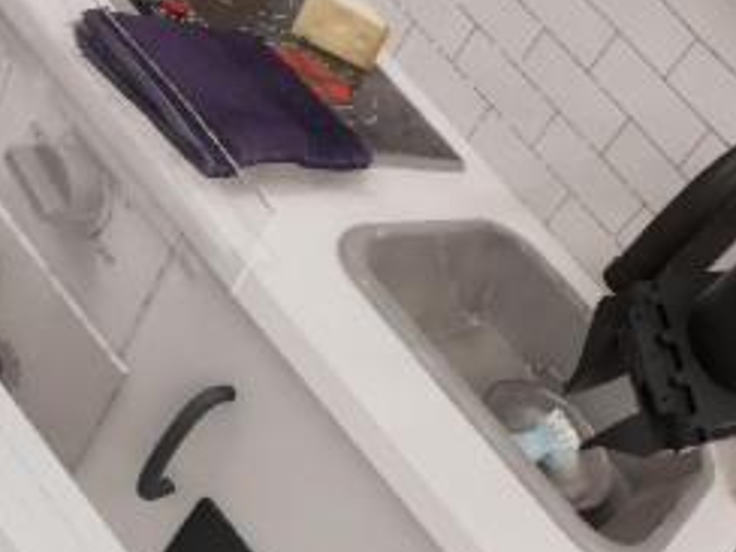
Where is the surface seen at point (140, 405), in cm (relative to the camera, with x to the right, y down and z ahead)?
(-10.8, 7.4, 44.0)

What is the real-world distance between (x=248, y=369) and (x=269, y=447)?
40 mm

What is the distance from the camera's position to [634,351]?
287 millimetres

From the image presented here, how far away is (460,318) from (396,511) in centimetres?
21.7

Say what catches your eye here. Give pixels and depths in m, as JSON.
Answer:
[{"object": "yellow cheese", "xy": [330, 31], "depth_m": 0.556}]

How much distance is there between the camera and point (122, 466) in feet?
1.51

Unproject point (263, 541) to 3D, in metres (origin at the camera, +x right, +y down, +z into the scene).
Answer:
(-0.046, 0.139, 0.389)

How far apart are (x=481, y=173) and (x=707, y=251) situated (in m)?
0.20

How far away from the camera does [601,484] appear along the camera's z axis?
406mm

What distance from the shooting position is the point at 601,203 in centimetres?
51.7

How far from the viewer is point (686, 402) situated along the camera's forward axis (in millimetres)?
269

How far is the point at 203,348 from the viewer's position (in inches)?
15.63

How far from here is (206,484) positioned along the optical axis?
0.41 meters

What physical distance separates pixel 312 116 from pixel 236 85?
0.04 meters

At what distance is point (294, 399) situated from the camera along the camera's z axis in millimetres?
358
